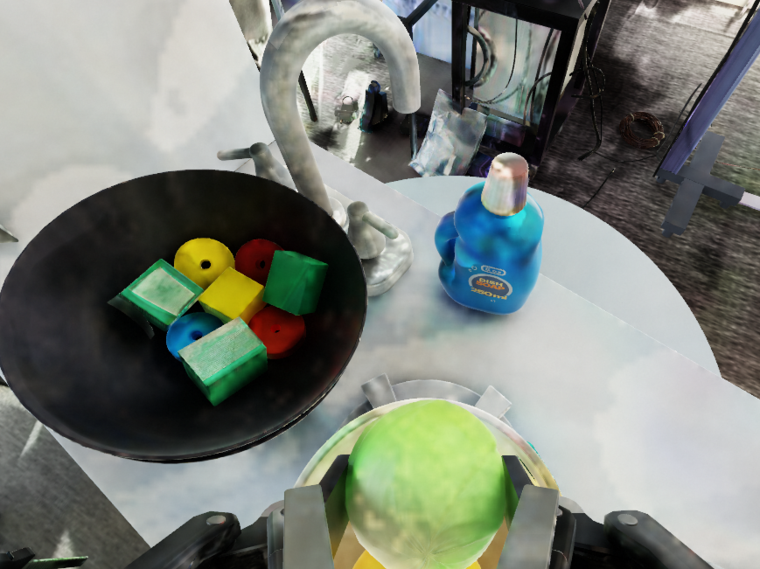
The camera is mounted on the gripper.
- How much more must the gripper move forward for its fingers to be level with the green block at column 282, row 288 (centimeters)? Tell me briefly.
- Around 10.4 cm to go.
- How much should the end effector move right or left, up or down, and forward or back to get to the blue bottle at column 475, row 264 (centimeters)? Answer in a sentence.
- 2.7 cm right, 8.8 cm up and 9.5 cm forward to get there.
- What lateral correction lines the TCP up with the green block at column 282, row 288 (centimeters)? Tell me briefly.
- Just about 9.7 cm left.
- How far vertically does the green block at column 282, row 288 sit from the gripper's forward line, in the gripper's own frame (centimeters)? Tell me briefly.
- Roughly 7.3 cm up.
